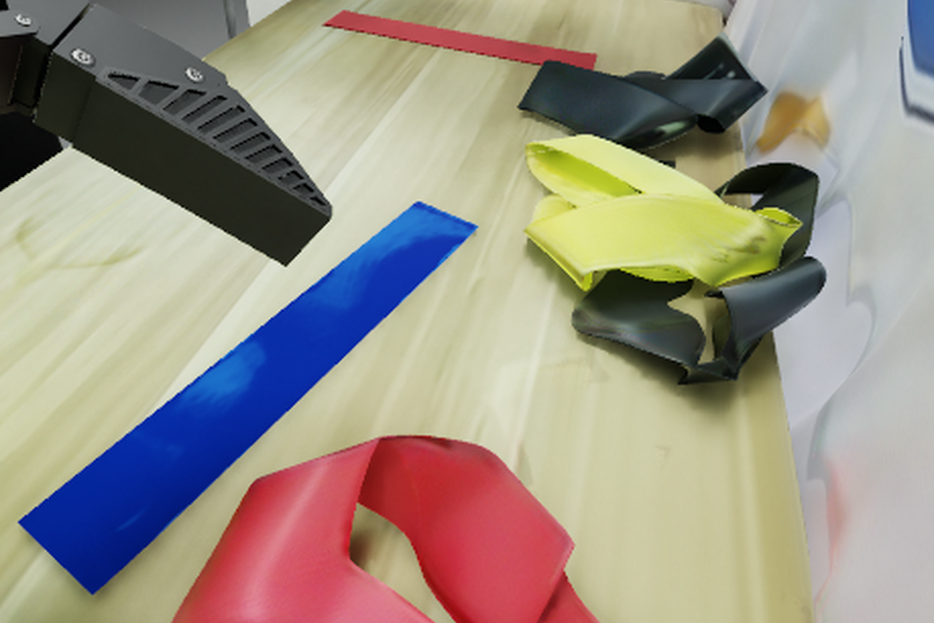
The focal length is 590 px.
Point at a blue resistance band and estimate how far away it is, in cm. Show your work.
Location: (277, 361)
Opposite edges: (55, 558), (444, 211)
Span in pixels = √((444 − 55)² + (558 − 211)²) = 521 px
True span ≈ 28.5 cm
Depth = focal length × true span / span in pixels = 590 × 28.5 / 521 = 32.3 cm
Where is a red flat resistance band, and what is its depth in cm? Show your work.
Location: (389, 31)
Opposite edges: (329, 18), (594, 64)
Span in pixels = √((594 − 329)² + (64 − 18)²) = 269 px
True span ≈ 29.2 cm
Depth = focal length × true span / span in pixels = 590 × 29.2 / 269 = 64.0 cm
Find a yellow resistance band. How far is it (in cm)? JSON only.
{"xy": [719, 245], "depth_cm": 33.6}
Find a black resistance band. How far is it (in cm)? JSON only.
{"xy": [666, 330], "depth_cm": 33.0}
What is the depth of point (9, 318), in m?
0.32
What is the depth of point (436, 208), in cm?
40.7
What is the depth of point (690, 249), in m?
0.34
